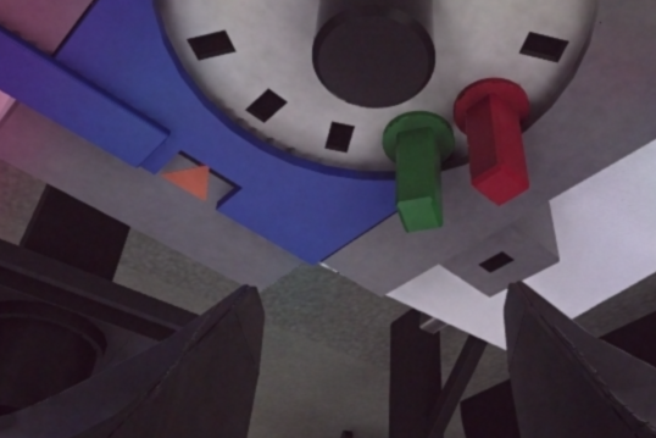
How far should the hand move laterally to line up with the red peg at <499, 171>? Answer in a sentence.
The sideways correction needed to align the end effector with the red peg at <499, 171> is 0.034 meters to the right.
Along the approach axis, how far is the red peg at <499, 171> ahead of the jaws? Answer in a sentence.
In the pointing direction, the distance still to close between the jaws and the red peg at <499, 171> is 0.062 meters.
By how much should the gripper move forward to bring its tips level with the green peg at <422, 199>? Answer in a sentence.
The gripper's remaining advance to be level with the green peg at <422, 199> is 0.063 meters.
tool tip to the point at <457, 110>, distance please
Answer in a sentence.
The distance from the fingertips to the point at <457, 110> is 0.107 meters.
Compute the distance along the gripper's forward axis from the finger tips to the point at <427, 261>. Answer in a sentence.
The approach depth from the fingertips to the point at <427, 261> is about 0.088 meters.
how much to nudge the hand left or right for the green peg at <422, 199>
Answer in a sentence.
For the fingers to line up with the green peg at <422, 199>, the hand should shift 0.012 meters to the right.
